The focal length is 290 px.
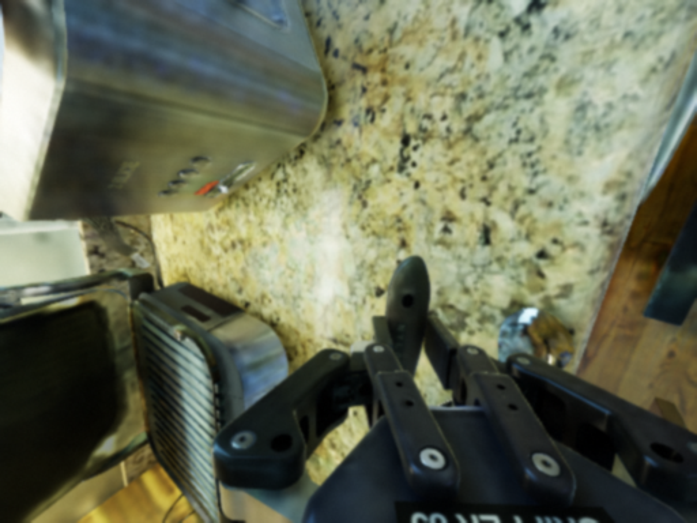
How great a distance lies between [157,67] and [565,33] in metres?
0.224

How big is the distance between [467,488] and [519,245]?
172 mm

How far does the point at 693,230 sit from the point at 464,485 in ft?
3.343

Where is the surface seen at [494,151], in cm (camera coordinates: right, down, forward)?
(9.9, -7.4, 19.7)

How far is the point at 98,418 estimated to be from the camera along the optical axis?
1.456 ft

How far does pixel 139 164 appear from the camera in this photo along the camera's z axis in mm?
217

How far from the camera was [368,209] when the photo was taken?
0.263m

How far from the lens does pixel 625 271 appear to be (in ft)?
2.793

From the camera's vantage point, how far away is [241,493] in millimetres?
70

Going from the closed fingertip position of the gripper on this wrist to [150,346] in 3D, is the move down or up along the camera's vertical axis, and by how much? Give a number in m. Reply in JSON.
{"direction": "down", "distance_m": 0.076}

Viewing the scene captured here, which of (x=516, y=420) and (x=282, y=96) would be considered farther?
(x=282, y=96)

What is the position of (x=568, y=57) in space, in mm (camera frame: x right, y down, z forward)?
(126, -117, 167)

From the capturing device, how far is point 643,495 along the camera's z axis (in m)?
0.065

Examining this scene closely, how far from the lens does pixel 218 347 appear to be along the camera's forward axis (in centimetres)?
31.1

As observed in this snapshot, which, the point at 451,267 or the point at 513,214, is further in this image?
the point at 451,267

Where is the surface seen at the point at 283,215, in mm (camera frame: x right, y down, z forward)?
(-73, -51, 328)

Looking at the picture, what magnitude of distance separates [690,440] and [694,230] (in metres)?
0.963

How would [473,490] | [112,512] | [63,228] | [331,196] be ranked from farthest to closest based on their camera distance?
[112,512] > [63,228] > [331,196] > [473,490]

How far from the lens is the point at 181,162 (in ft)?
0.767

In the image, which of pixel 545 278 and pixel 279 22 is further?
pixel 279 22

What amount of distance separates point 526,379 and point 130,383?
0.590 m

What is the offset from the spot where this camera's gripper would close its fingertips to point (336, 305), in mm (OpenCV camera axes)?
(-44, 6, 139)

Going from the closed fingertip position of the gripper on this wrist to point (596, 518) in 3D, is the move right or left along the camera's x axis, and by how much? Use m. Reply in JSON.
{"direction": "right", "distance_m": 0.019}

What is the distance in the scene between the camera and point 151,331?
39.3 cm

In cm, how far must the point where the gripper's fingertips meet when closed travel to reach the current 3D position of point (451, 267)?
8.6

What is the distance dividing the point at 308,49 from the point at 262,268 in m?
0.238

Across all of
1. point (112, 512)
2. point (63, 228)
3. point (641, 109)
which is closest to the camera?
point (641, 109)
